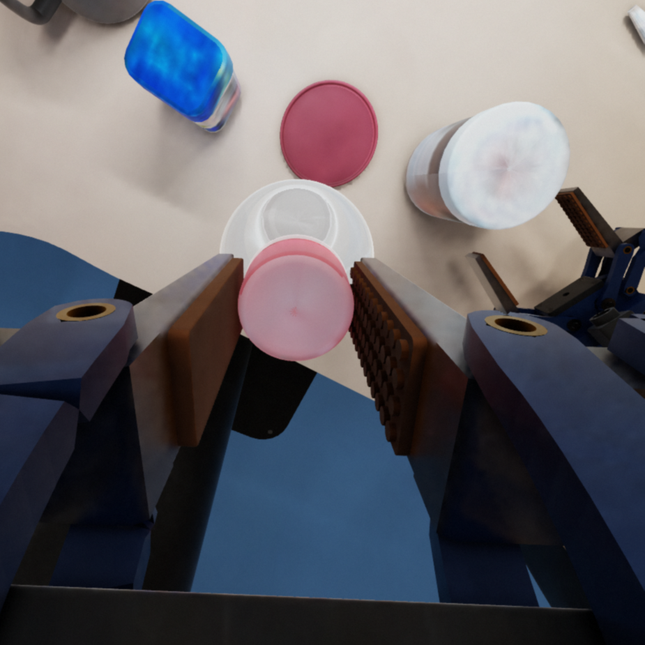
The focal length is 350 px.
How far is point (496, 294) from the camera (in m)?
0.29
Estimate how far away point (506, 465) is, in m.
0.04
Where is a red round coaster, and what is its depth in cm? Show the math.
Pixel: (317, 139)
Edges: (282, 119), (376, 145)
Apparent size = sqrt((376 - 282)^2 + (145 - 119)^2) = 98 px
Actual size: about 9.2 cm
Depth = focal length * actual size / apparent size = 350 * 9.2 / 98 = 32.9 cm
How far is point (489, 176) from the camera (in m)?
0.24
